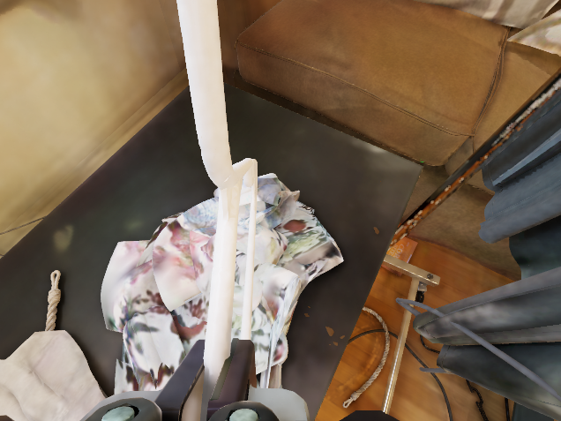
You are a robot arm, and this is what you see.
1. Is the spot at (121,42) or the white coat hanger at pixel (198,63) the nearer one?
The white coat hanger at pixel (198,63).
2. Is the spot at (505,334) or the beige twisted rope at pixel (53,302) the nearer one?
The spot at (505,334).
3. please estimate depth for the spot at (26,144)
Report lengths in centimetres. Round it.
73 centimetres.
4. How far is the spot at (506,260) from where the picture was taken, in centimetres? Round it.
84 centimetres.
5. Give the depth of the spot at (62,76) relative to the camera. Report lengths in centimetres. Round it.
74 centimetres.
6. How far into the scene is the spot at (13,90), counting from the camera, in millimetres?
654 millimetres.
